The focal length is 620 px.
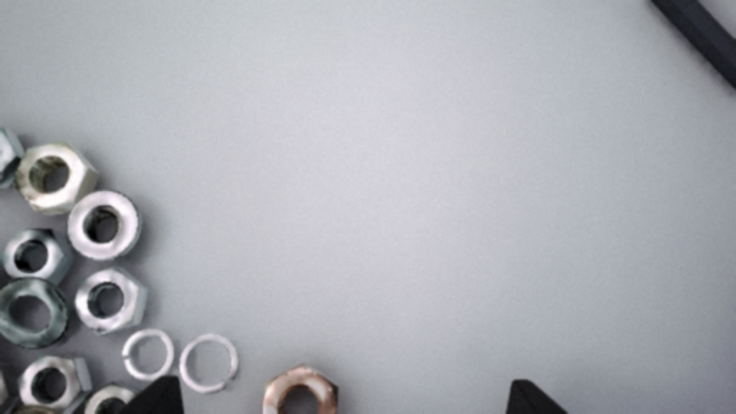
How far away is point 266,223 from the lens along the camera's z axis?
14.8 cm

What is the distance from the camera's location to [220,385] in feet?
0.450

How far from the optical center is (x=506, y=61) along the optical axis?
15.9 centimetres

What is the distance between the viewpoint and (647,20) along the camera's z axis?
0.162m

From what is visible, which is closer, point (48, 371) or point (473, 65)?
point (48, 371)

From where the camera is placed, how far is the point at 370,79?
0.157 m

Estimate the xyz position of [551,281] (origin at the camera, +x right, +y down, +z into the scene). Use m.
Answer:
(0.044, 0.018, 0.147)

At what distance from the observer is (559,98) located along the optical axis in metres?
0.157

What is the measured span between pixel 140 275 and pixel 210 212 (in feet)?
0.071

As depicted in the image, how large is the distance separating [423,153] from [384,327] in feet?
0.142

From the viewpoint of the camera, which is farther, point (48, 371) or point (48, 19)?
point (48, 19)

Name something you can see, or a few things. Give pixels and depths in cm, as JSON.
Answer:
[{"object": "nut", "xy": [32, 385], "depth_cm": 13.3}, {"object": "metal fastener", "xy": [78, 222], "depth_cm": 13.8}]

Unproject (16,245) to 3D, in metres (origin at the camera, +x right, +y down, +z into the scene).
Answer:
(-0.078, 0.009, 0.138)

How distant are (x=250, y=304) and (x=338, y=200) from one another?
0.032m

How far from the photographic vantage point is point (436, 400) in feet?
0.462

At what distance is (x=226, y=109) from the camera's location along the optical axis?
6.05 inches
